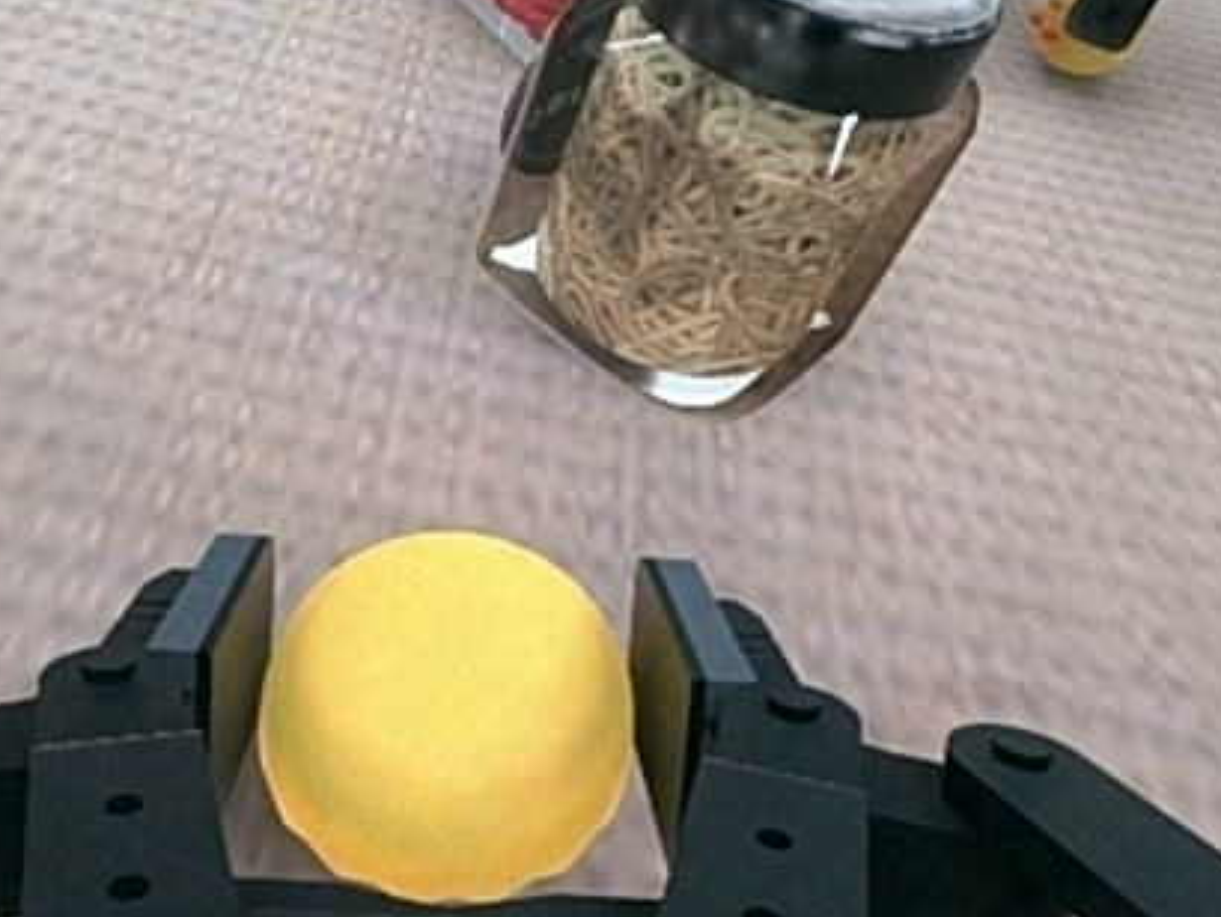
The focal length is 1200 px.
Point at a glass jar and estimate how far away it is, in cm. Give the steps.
Location: (629, 257)
Edges: (525, 71), (878, 283)
Span in pixels = sqrt((878 - 525)^2 + (283 - 71)^2) = 412 px
Physical span: about 8.5 cm
Depth = focal length * physical span / span in pixels = 1200 * 8.5 / 412 = 24.8 cm
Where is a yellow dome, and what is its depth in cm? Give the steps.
Location: (463, 763)
Edges: (259, 717), (634, 717)
Span in pixels = 634 - 259 = 375 px
Physical span: about 4.5 cm
Depth = focal length * physical span / span in pixels = 1200 * 4.5 / 375 = 14.4 cm
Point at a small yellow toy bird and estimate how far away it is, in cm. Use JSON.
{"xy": [1058, 46], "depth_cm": 41.3}
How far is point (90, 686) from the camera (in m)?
0.106
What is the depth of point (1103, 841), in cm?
9.1
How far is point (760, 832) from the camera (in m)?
0.081
